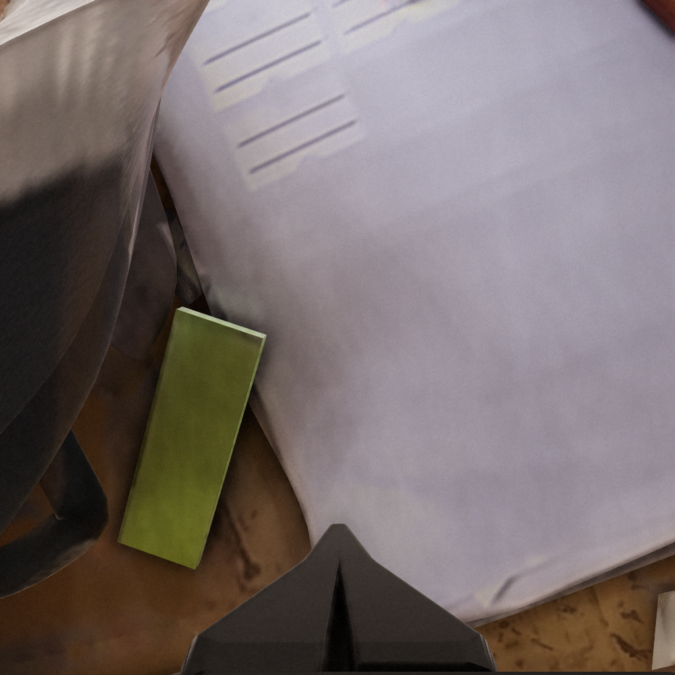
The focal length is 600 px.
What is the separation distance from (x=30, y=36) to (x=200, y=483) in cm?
13.3

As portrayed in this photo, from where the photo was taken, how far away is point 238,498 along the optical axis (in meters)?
0.189

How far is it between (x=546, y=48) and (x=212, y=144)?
0.092 m

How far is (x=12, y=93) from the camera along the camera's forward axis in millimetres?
70

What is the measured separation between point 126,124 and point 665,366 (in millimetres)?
153

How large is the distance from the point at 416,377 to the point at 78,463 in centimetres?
10.0

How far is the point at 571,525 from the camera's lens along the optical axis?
0.580ft

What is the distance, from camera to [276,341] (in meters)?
0.173

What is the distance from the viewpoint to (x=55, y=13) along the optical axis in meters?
0.076

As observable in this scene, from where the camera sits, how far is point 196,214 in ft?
0.552

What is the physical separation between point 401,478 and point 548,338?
2.31 inches

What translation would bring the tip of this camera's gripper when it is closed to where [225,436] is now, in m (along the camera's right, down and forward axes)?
(-0.032, -0.027, 0.011)

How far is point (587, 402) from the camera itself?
0.172m

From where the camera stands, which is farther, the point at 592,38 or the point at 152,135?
the point at 592,38

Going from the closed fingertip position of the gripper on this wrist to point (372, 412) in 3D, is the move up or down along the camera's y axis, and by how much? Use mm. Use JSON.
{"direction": "up", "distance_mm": 34}

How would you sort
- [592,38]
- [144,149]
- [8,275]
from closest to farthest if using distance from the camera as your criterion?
[8,275] → [144,149] → [592,38]

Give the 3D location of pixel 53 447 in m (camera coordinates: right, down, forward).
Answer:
(-0.063, 0.024, 0.135)

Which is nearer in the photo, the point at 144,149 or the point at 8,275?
the point at 8,275

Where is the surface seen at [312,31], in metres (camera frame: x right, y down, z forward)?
(-0.007, -0.081, 0.159)

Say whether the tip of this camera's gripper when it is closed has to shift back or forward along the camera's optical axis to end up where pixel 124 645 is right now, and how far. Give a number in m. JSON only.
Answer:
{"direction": "forward", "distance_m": 0.035}

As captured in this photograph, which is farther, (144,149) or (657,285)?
(657,285)

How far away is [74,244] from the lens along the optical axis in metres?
0.095

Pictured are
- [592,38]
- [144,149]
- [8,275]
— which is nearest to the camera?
[8,275]

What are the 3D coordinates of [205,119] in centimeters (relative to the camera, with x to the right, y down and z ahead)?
(-3.6, -5.9, 16.4)

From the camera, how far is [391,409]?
0.574 feet

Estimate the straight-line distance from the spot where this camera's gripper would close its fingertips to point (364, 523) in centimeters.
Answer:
2.1

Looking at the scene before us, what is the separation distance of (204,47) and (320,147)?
0.132 feet
